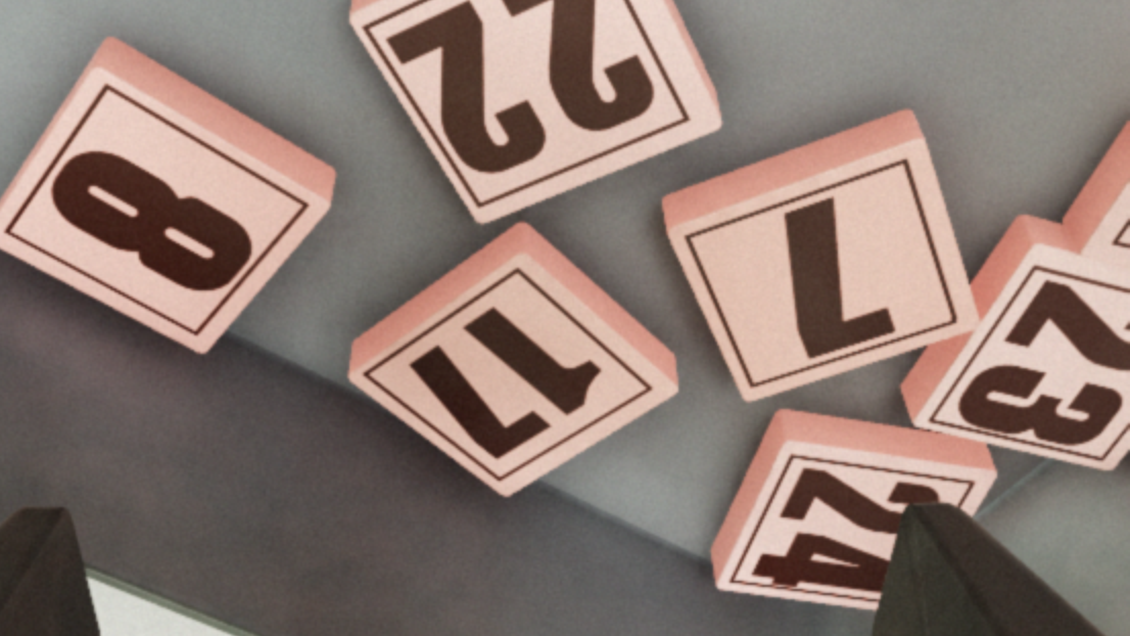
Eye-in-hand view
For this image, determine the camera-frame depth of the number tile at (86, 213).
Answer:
169 millimetres
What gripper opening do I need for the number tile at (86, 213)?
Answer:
30 millimetres
